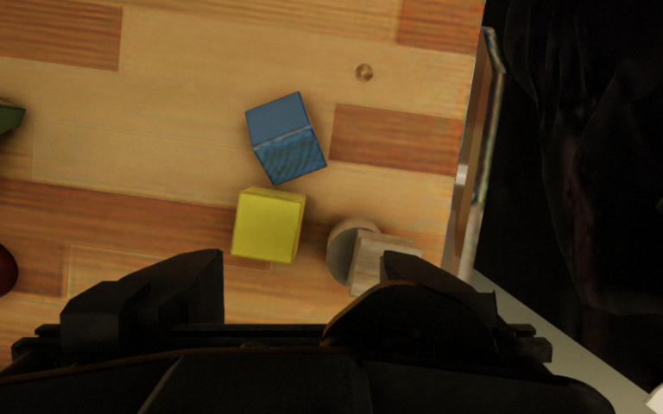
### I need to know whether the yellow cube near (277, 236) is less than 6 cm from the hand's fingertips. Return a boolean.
False

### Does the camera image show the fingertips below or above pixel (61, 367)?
Above

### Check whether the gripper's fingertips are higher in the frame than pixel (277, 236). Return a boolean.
False

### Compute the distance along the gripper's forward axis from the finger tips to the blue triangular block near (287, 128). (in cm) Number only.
8.6

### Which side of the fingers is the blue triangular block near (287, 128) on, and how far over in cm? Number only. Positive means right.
-1.2

